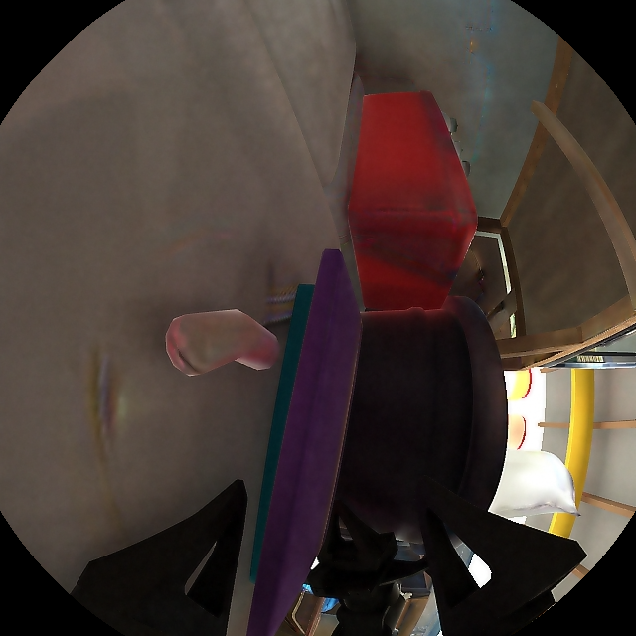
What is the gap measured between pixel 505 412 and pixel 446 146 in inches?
14.43

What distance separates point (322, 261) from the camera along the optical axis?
115mm

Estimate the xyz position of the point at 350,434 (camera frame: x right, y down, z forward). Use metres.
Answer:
(0.037, 0.133, 0.271)

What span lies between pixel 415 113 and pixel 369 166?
0.206 meters

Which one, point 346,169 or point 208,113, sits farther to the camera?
point 346,169

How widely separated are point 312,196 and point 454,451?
28.0 centimetres

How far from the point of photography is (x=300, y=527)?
8.4 cm

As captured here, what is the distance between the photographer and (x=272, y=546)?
6.8 centimetres

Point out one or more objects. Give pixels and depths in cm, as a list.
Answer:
- purple notebook [304,517]: 8.9 cm
- round black container [487,412]: 20.9 cm
- red crate [430,240]: 29.2 cm
- bent pink cylinder [196,340]: 5.5 cm

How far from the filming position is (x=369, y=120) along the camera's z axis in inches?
14.52

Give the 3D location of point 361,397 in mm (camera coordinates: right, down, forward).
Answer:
(50, 92, 286)

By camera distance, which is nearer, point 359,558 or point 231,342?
point 231,342

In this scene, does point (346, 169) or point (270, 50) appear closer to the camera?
point (270, 50)

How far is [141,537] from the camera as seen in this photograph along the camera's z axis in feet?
0.139

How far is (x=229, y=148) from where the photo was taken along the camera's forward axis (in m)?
0.076

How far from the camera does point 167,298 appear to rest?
2.43 inches

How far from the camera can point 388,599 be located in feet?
0.462

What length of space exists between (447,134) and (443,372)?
0.367m
